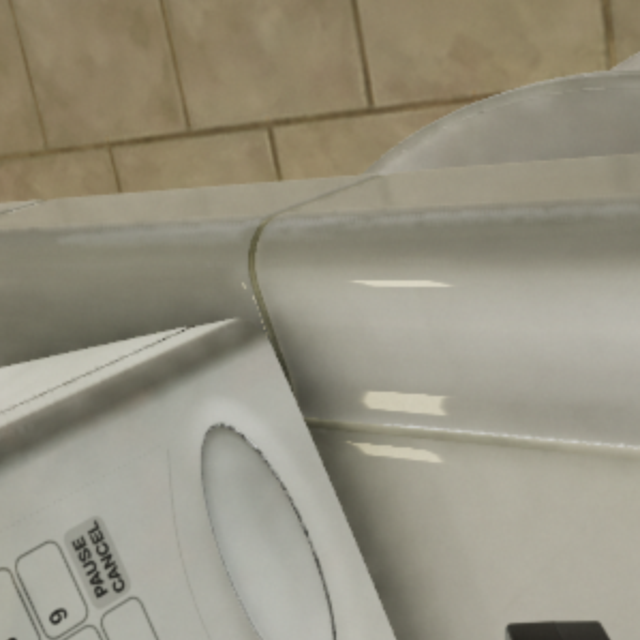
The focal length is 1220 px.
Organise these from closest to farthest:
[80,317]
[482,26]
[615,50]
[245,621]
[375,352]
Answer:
[245,621] < [375,352] < [80,317] < [615,50] < [482,26]

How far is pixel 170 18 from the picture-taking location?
1.582 m

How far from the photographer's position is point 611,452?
0.862 ft

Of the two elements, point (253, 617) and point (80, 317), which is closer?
point (253, 617)

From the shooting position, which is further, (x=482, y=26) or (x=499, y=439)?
(x=482, y=26)

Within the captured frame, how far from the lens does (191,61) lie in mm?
1581

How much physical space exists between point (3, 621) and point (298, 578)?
0.250 ft

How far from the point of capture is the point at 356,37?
140.9 cm

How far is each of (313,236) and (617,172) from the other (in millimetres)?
72

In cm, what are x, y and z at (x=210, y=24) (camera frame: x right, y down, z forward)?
(-13.7, -36.9, 154.2)

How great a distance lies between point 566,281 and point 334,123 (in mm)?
1237

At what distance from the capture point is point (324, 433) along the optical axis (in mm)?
315

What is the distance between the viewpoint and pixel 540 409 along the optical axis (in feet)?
0.887

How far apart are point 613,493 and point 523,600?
0.042m

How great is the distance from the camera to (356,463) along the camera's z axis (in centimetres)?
31.1

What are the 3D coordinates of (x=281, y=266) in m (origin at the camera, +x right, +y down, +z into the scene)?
(-0.009, -0.013, 0.300)

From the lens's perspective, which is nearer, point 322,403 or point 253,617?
point 253,617

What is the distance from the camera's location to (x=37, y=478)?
235 millimetres

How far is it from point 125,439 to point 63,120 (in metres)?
1.591

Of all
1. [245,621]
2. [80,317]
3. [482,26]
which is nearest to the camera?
[245,621]

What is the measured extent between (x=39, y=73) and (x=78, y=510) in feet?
5.337

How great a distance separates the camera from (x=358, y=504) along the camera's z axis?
31.5 cm

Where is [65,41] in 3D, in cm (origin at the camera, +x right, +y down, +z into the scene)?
(-35.6, -38.9, 172.1)
